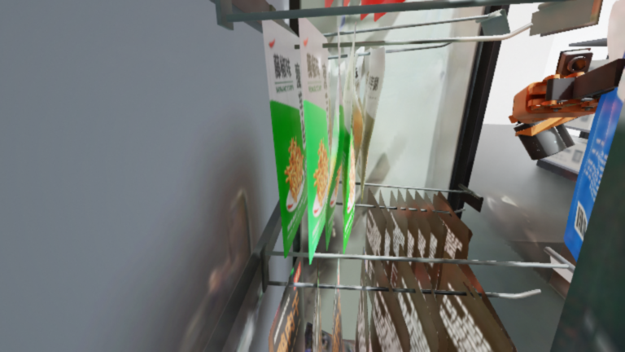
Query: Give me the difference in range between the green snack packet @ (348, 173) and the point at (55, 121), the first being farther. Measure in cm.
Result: 21.7 centimetres.
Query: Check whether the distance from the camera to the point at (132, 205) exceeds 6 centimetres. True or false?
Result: True.
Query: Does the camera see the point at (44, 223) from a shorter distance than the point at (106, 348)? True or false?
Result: True.
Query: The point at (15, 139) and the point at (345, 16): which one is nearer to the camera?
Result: The point at (15, 139).
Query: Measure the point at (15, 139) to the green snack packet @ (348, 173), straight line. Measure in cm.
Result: 26.9 centimetres.
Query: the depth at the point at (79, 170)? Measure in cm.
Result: 11.1 centimetres.
